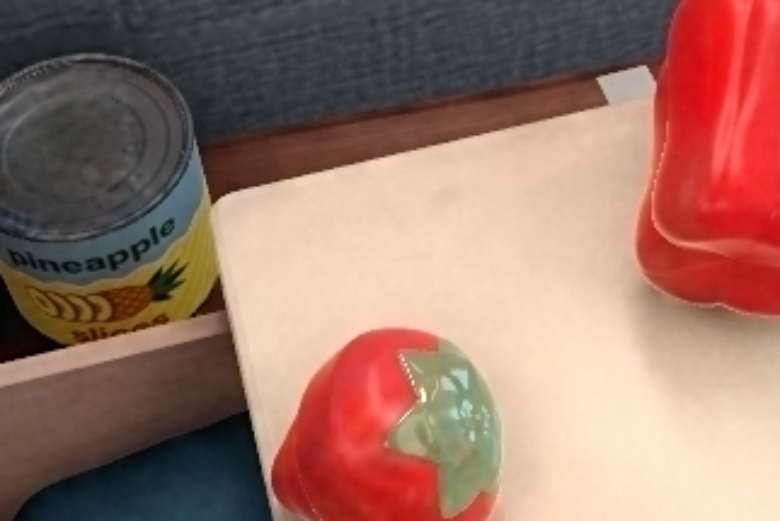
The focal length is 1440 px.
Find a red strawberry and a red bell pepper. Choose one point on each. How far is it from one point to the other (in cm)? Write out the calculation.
Red strawberry: pixel (425, 444), depth ~ 23.2 cm
Red bell pepper: pixel (773, 119), depth ~ 25.6 cm
Offset across the image ~ 8.6 cm
Depth offset = 25.6 - 23.2 = 2.4 cm
Total distance = sqrt(offset across the image**2 + depth offset**2) = sqrt(8.6**2 + 2.4**2) = 8.9 cm
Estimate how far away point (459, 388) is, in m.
0.24
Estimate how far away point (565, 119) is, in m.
0.31
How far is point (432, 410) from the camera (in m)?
0.23
